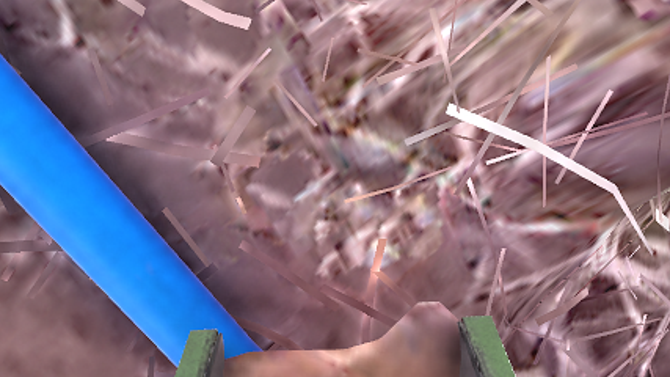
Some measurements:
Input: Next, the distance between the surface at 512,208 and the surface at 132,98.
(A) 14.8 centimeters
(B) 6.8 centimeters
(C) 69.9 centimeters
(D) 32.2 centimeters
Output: A
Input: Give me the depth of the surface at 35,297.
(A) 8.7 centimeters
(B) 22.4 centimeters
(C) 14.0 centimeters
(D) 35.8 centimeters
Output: B
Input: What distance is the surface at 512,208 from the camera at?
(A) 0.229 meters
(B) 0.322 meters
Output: A
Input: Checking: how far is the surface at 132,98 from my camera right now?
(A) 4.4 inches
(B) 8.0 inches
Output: B
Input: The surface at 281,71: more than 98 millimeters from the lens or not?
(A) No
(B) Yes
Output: B
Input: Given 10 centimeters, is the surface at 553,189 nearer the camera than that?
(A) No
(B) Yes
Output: A
